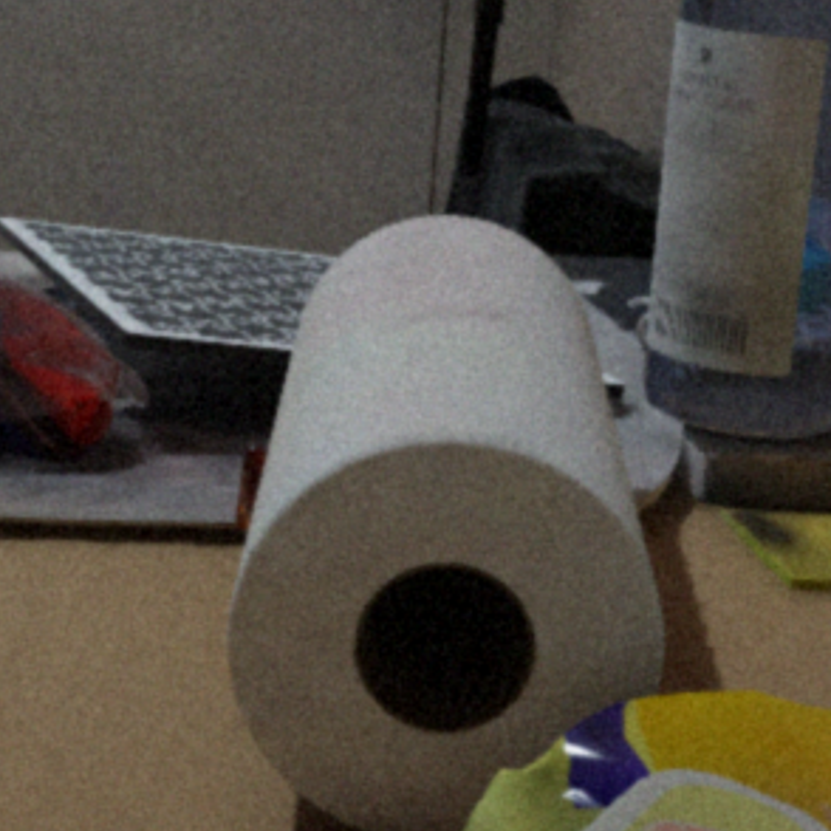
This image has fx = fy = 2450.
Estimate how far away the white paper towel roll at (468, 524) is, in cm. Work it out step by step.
Real size ≈ 10.3 cm
Endpoints: (235, 582), (630, 484)
Apparent size = sqrt((630 - 235)^2 + (582 - 484)^2) = 407 px
Depth = focal length * real size / apparent size = 2450 * 10.3 / 407 = 62.0 cm
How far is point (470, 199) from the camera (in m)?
1.966
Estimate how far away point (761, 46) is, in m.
0.865
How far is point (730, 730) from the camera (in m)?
0.534
